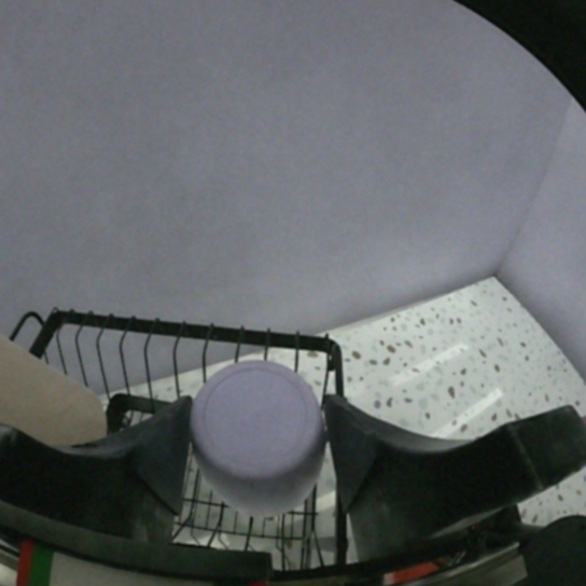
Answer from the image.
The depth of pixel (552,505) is 30.6 centimetres.
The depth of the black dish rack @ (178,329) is 23.7 centimetres.
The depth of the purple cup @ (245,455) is 10.2 centimetres.
